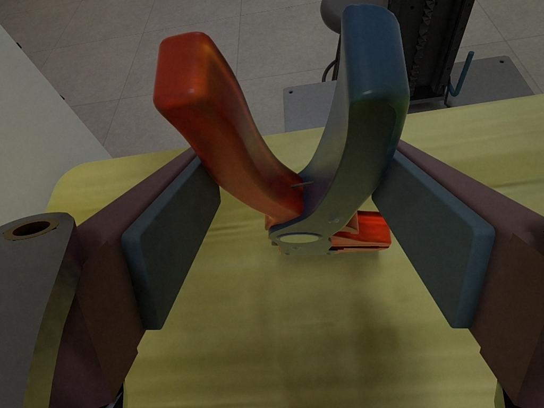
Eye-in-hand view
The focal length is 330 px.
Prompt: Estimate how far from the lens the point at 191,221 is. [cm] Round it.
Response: Somewhere near 8 cm.

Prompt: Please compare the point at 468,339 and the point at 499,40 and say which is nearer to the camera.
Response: The point at 468,339, by the look of it.

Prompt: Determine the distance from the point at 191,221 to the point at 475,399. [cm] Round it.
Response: It's about 20 cm.

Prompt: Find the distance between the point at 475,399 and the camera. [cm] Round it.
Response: Roughly 18 cm.

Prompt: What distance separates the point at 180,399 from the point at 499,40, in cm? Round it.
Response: About 182 cm apart.

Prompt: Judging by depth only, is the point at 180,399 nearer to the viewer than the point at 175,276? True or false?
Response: false

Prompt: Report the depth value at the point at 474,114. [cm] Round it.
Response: I'd say 29 cm.

